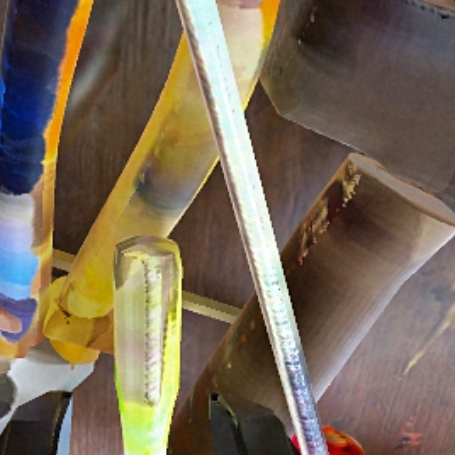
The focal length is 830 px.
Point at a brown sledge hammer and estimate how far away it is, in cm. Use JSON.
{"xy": [376, 55], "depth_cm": 15.6}
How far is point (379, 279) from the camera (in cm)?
18.0
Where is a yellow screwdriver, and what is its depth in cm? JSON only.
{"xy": [150, 321], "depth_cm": 17.8}
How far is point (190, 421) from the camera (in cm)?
20.1
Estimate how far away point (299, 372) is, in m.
0.18
